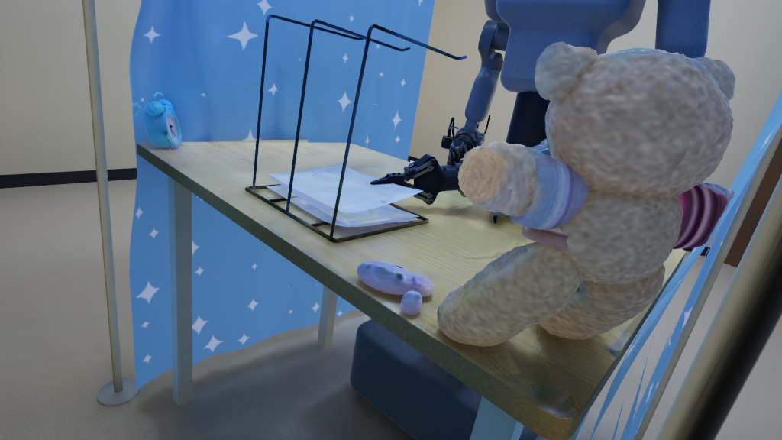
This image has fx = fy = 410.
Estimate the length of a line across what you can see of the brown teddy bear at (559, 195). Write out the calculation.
True span ≈ 20.5 cm
Edges: (458, 180), (719, 220)
Span in pixels = √((719 - 458)² + (220 - 180)²) = 264 px
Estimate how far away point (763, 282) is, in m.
0.18
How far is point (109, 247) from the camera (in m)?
1.03
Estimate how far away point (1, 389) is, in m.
1.14
